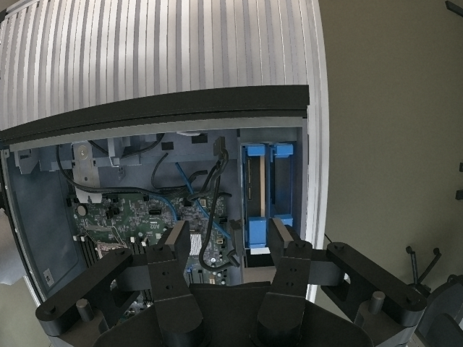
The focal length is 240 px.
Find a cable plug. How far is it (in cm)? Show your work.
Location: (216, 150)
Edges: (219, 136), (219, 159)
Size in the image = 159 - 136 = 23 px
Actual size ≈ 1.9 cm
Depth = focal length × actual size / size in the image = 240 × 1.9 / 23 = 19.8 cm
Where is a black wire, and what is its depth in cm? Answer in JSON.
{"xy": [226, 156], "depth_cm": 18.3}
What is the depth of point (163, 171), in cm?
39.8
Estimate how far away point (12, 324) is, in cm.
49.0
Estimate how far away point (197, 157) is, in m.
0.302
